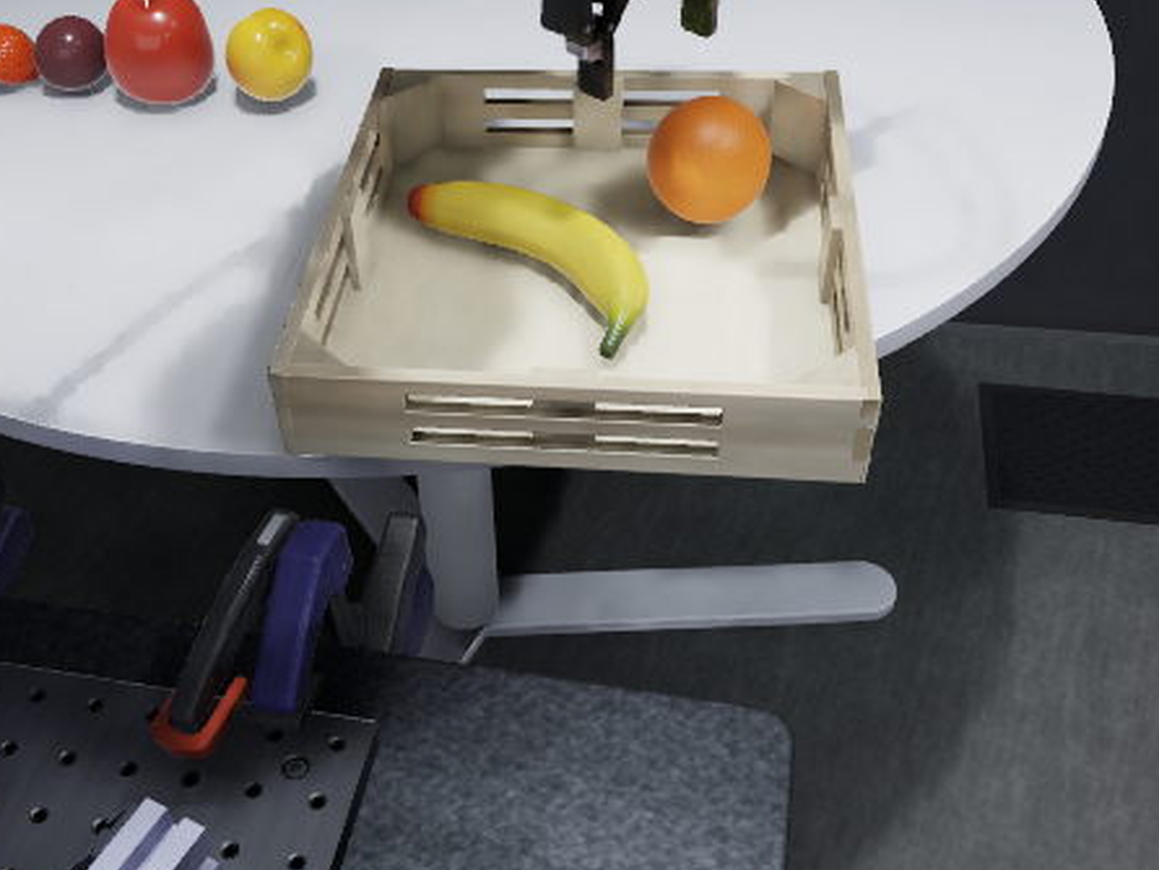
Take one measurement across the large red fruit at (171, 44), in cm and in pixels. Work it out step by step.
Actual size: about 7.3 cm
Opposite edges: (103, 44), (212, 44)
Apparent size = 212 - 103 = 109 px
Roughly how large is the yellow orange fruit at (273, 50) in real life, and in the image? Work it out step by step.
Actual size: about 5.9 cm
Opposite edges: (239, 85), (301, 23)
Apparent size = sqrt((301 - 239)^2 + (85 - 23)^2) = 88 px
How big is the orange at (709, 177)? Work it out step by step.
Actual size: about 7.0 cm
Opposite edges: (709, 96), (709, 223)
Apparent size = 223 - 96 = 127 px
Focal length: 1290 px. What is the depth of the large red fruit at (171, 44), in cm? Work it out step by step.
Depth = focal length * actual size / apparent size = 1290 * 7.3 / 109 = 86.4 cm
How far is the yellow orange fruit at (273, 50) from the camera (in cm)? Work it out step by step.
Depth = focal length * actual size / apparent size = 1290 * 5.9 / 88 = 86.5 cm
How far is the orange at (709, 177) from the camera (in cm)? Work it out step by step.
Depth = focal length * actual size / apparent size = 1290 * 7.0 / 127 = 71.1 cm
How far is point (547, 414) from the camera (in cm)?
60.3
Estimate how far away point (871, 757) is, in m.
1.349
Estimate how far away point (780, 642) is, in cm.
146.1
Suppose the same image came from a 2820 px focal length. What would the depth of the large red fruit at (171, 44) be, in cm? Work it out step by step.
Depth = focal length * actual size / apparent size = 2820 * 7.3 / 109 = 188.9 cm
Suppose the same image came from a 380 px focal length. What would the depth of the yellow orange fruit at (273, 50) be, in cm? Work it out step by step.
Depth = focal length * actual size / apparent size = 380 * 5.9 / 88 = 25.5 cm
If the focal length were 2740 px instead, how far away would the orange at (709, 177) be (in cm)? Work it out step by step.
Depth = focal length * actual size / apparent size = 2740 * 7.0 / 127 = 151.0 cm
